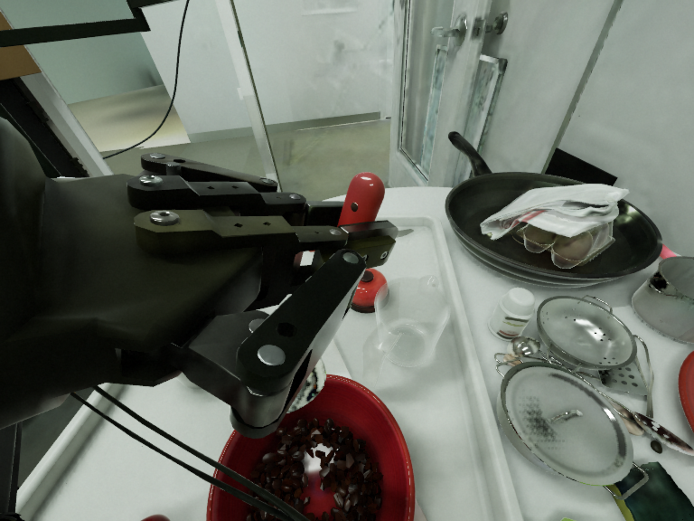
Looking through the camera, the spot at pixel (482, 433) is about 26.5cm away.
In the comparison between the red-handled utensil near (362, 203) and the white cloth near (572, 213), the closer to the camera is the red-handled utensil.
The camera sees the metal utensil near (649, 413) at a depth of 27.8cm.
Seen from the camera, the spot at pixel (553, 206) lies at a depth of 41.6cm.
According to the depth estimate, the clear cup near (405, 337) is 28.0cm from the camera.
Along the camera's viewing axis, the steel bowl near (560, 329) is 35.6cm out.
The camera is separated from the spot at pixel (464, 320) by 35.0cm.
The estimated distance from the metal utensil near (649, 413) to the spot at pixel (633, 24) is 75.7cm.
